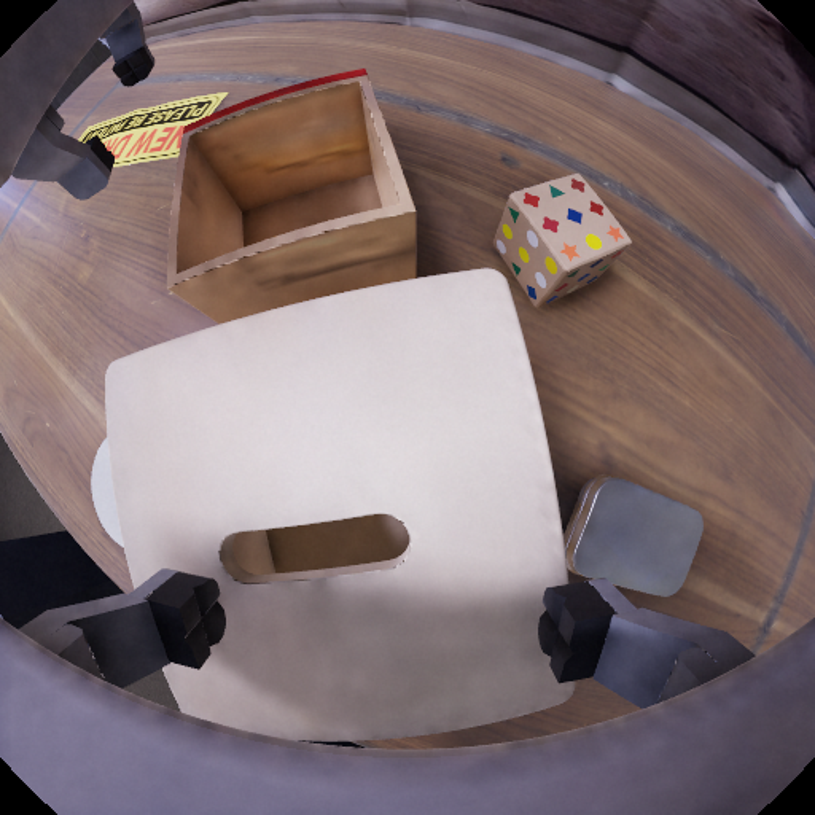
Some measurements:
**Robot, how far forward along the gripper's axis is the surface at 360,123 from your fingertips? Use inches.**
To be level with the surface at 360,123, the gripper must still advance 4.7 inches.

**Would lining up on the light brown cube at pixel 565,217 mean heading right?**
yes

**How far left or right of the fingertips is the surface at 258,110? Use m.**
Laterally, the surface at 258,110 lies away from the gripper tips by 0.076 metres to the left.

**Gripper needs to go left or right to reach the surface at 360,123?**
Relative to the gripper, the surface at 360,123 is on the left.

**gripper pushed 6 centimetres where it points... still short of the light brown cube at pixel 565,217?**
yes

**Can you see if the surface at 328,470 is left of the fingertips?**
yes

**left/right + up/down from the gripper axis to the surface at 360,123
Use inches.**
The in-plane displacement from the gripper axis to the surface at 360,123 amounts to 0.9 inches to the left and 8.5 inches up.

